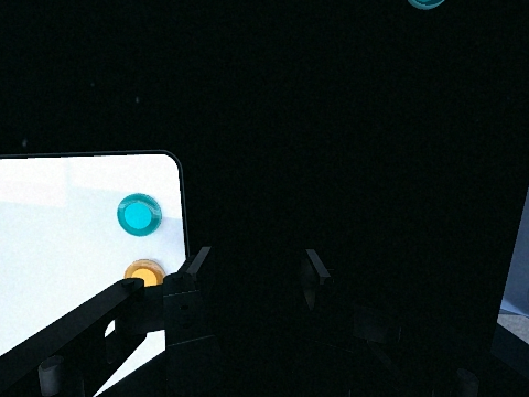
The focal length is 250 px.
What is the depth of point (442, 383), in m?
0.07
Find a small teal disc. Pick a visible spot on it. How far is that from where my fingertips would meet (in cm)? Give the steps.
Where the fingertips would meet: at (258, 266), depth: about 14.9 cm
Small teal disc: at (132, 207), depth: about 16.8 cm
Ahead = object depth - fingertip depth = 16.8 - 14.9 = 1.9 cm
Right of the fingertips: about -8.4 cm
Down from the fingertips: about -3.4 cm
Total distance = sqrt(ahead^2 + right^2 + down^2) = sqrt(1.9^2 + (-8.4)^2 + (-3.4)^2) = 9.3 cm
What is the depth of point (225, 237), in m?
0.18
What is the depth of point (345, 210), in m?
0.18
